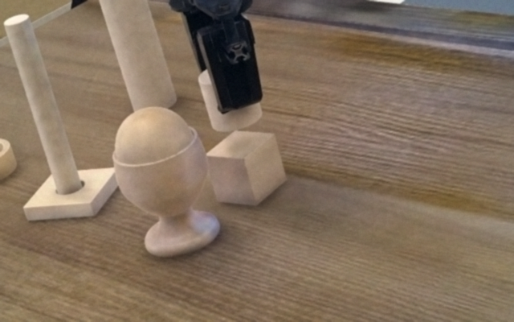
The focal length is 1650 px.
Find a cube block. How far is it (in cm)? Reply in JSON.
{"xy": [254, 166], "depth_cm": 90.9}
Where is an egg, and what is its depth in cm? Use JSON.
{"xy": [154, 144], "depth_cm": 85.6}
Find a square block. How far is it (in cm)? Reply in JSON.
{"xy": [83, 204], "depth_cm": 95.2}
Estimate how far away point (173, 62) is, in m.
1.15
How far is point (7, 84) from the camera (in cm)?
118.8
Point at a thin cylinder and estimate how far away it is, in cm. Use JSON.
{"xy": [53, 142], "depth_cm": 95.5}
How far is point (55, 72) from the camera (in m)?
1.19
